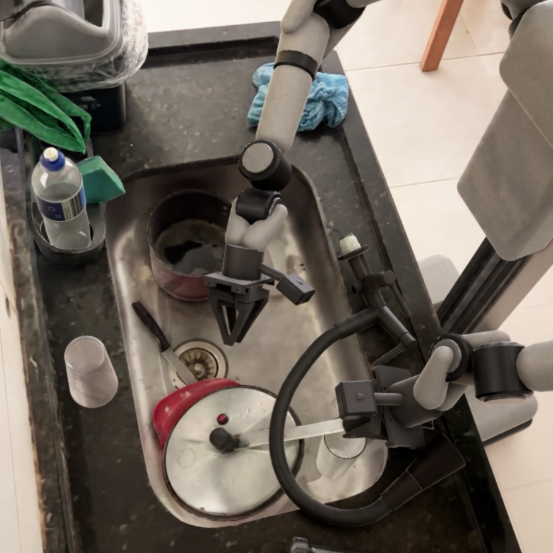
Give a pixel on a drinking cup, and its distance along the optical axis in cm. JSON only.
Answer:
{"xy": [83, 363], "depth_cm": 92.5}

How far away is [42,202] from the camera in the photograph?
3.224 ft

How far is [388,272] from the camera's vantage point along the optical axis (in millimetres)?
1047

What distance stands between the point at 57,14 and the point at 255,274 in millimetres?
430

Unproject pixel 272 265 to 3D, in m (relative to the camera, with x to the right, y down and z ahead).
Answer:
(-0.007, -0.019, 1.343)

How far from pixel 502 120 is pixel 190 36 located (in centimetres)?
52.9

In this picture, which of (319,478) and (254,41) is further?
(254,41)

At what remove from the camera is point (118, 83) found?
112.4 centimetres

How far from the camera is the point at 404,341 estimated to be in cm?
106.9

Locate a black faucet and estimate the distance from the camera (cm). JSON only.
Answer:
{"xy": [363, 278], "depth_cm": 110.9}

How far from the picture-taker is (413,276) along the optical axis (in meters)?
1.153

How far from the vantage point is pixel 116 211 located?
125.2cm

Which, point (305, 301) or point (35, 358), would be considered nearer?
point (35, 358)

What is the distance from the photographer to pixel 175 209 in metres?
1.286

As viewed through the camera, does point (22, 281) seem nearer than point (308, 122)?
Yes

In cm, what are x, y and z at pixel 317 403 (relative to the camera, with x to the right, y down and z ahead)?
(6.3, 19.6, 123.6)

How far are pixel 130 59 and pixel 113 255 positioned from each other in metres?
0.325

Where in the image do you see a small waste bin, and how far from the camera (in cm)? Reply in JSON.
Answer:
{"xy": [38, 33], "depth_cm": 103.0}

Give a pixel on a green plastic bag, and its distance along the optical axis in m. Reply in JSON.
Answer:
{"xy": [27, 100], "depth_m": 1.067}

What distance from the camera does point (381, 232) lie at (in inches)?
46.58

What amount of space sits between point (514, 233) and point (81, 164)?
2.148 ft
